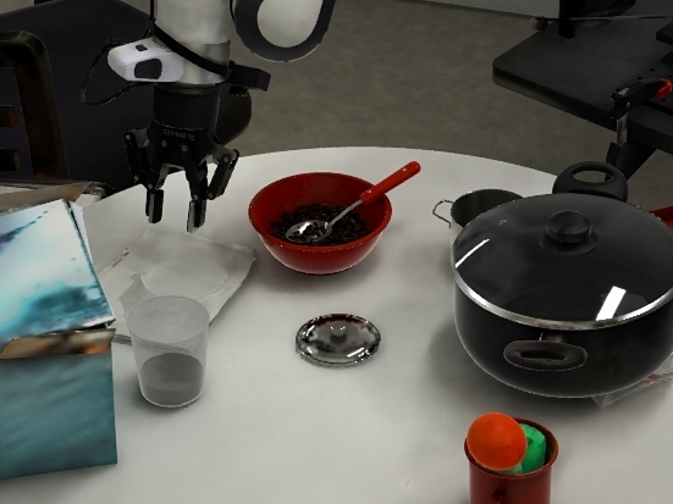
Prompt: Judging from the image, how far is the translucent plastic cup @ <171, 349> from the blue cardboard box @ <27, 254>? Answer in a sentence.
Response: The vector from the translucent plastic cup @ <171, 349> to the blue cardboard box @ <27, 254> has a length of 0.18 m.

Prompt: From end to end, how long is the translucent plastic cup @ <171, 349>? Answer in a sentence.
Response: The length of the translucent plastic cup @ <171, 349> is about 0.12 m.

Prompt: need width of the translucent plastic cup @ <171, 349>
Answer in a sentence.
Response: The breadth of the translucent plastic cup @ <171, 349> is about 0.08 m.

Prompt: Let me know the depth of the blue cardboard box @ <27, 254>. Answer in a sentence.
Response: The distance between the lens and the blue cardboard box @ <27, 254> is 2.60 m.

